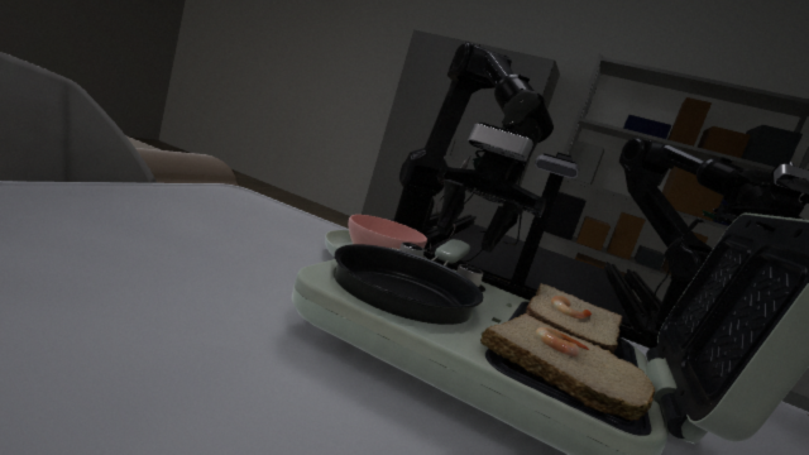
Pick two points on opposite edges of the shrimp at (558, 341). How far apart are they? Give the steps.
Physical size ≈ 4.0 cm
Endpoints: (536, 330), (578, 351)
Apparent size = sqrt((578 - 536)^2 + (351 - 330)^2) = 47 px
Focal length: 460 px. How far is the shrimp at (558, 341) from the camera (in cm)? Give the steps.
Depth = focal length * physical size / apparent size = 460 * 4.0 / 47 = 39.1 cm
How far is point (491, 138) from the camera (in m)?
0.581
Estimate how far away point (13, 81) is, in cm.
79.1
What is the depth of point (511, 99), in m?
0.700
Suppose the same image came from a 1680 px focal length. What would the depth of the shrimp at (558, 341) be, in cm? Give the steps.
Depth = focal length * physical size / apparent size = 1680 * 4.0 / 47 = 143.0 cm
